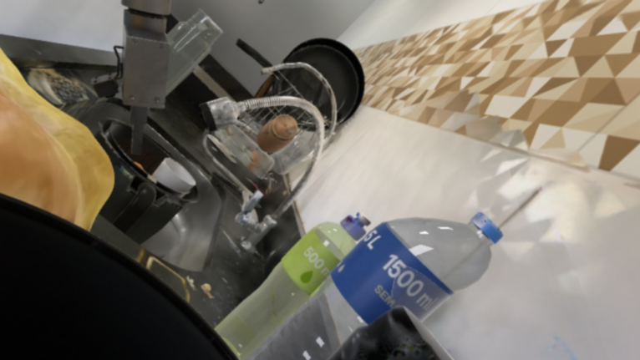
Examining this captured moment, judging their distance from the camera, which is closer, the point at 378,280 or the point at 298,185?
the point at 378,280

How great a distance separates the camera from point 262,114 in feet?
5.02

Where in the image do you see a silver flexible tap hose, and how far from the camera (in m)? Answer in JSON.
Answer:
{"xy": [228, 115], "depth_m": 0.611}

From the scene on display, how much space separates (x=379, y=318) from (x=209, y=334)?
0.12 meters

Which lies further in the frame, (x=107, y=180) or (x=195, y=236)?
(x=195, y=236)

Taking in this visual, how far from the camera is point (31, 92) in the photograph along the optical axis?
12.91 inches

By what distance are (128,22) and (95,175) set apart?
25.0cm

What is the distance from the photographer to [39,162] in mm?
230

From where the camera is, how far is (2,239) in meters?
0.17

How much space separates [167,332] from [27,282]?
6.4cm

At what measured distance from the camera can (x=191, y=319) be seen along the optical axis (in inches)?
7.93

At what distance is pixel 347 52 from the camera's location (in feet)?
4.01

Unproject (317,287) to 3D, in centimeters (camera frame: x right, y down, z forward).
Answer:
(-0.2, 12.0, 46.0)

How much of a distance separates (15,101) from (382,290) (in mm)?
303

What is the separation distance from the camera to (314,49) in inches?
45.88

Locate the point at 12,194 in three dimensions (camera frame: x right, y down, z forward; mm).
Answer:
(-154, 7, 206)

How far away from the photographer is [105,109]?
0.92 meters

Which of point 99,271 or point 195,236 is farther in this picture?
point 195,236
